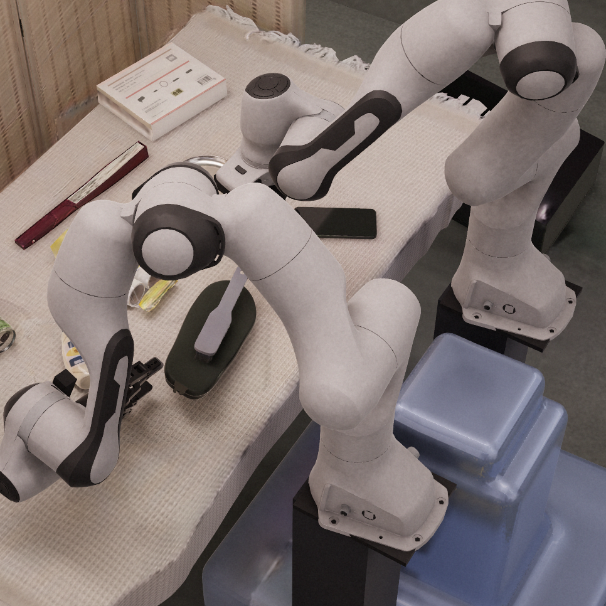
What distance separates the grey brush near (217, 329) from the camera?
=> In this image, the depth of the grey brush near (217, 329) is roughly 230 cm.
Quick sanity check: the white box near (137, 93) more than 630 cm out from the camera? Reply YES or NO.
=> NO
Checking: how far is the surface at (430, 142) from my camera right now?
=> The surface at (430, 142) sits 275 cm from the camera.
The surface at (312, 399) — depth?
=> Along the camera's viewing axis, the surface at (312, 399) is 187 cm out.
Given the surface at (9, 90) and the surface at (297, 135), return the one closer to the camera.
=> The surface at (9, 90) and the surface at (297, 135) differ in depth, and the closer of them is the surface at (297, 135).
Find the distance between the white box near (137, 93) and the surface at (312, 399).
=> The distance of the white box near (137, 93) from the surface at (312, 399) is about 112 cm.
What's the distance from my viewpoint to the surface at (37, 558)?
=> The z-distance from the camera to the surface at (37, 558) is 211 cm.
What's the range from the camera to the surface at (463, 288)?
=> The distance between the lens and the surface at (463, 288) is 243 cm.
